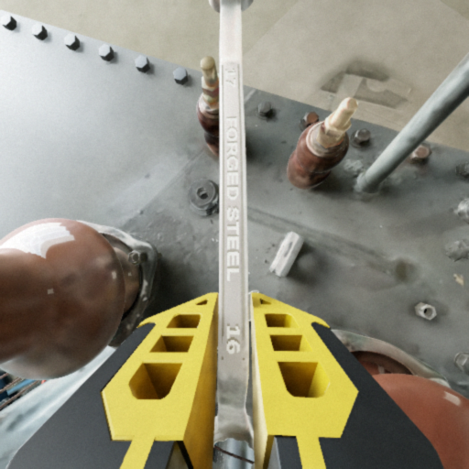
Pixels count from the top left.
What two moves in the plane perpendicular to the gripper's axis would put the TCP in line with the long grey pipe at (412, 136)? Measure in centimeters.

Right 16.8cm, then up 7.9cm

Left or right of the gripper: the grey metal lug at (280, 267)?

Right

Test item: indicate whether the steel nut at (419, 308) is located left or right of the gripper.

Right

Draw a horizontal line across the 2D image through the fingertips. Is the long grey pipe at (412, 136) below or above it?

Above

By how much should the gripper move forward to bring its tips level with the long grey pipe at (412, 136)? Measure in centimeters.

About 12.9cm

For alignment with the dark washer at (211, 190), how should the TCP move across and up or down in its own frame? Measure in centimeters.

Left 3.5cm, then up 1.7cm

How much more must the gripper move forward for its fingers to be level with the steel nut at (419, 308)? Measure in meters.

About 0.076m

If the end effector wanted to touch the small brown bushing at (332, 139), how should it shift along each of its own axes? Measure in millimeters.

Right 82mm, then up 76mm, then forward 105mm

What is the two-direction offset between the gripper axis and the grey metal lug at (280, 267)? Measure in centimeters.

Right 4.8cm, then down 4.6cm

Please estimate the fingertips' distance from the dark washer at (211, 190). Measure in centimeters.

About 17.1cm

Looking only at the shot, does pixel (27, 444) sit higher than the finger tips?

No

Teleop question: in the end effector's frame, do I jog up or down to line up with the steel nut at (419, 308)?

Down

